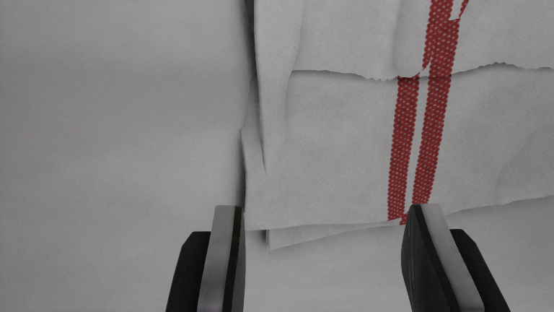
Depth of pixel (345, 238) from the viewer?
A) 920 millimeters
B) 262 millimeters
C) 491 millimeters
D) 1722 millimeters
=> B
Is pixel (60, 264) more distant from the camera than 100 millimeters?
A) Yes
B) No
=> A
How far is it from pixel (536, 174) over to pixel (60, 264)?
A) 345 millimeters
B) 227 millimeters
C) 524 millimeters
D) 796 millimeters
=> B
I'd like to know the distance between pixel (173, 158) and pixel (345, 238).
A) 99 millimeters
B) 158 millimeters
=> A
How long would a straight line from pixel (219, 42) to pixel (335, 133) be?
A) 38 millimeters
B) 60 millimeters
=> B
which one is more distant pixel (360, 7) or pixel (536, 174)
A) pixel (360, 7)
B) pixel (536, 174)
=> B
Is pixel (335, 133) at less than 400 millimeters from the camera?
A) Yes
B) No
=> A
Along the viewing direction, how far away is pixel (219, 42)?
A) 116 millimeters
B) 42 millimeters
C) 193 millimeters
D) 70 millimeters
=> C
